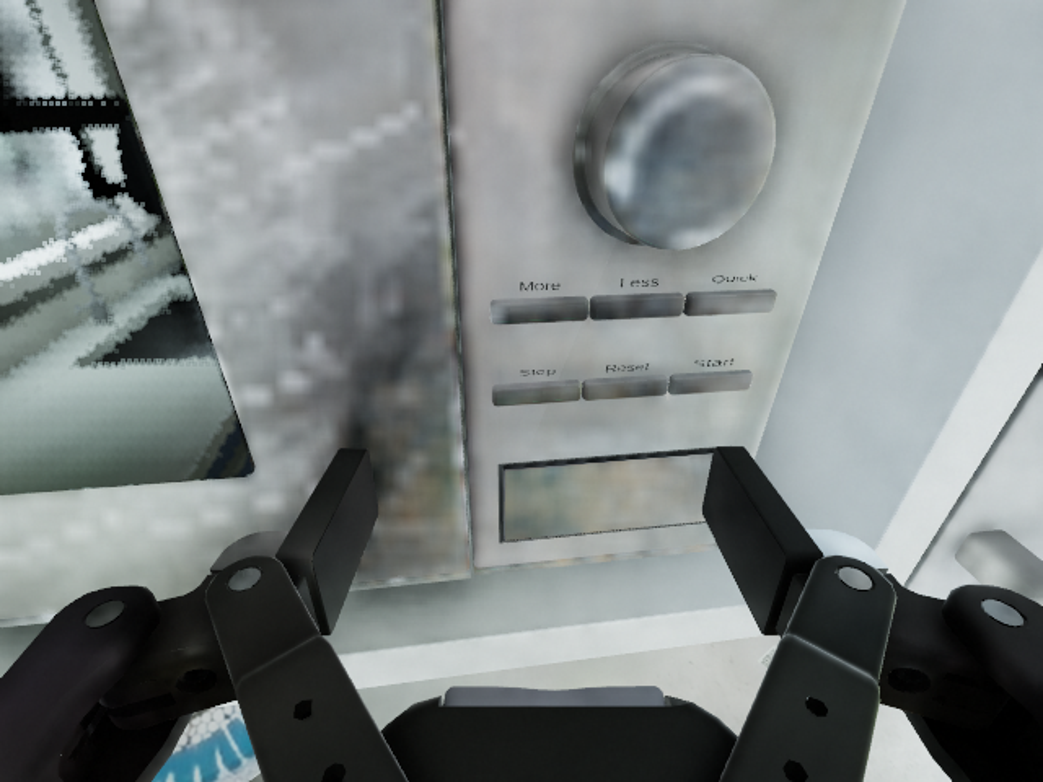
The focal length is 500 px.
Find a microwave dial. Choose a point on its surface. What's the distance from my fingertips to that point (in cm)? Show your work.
Where the fingertips would meet: pixel (538, 450), depth ≈ 13.8 cm
Microwave dial: pixel (703, 118), depth ≈ 8.2 cm
Ahead = object depth - fingertip depth = 8.2 - 13.8 = -5.6 cm
Right of the fingertips ≈ 2.5 cm
Down from the fingertips ≈ -6.2 cm
Straight-line distance = √(ahead² + right² + down²) = √((-5.6)² + 2.5² + (-6.2)²) = 8.7 cm
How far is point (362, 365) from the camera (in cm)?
11.2
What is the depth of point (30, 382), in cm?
10.3
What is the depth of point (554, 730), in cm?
6.2
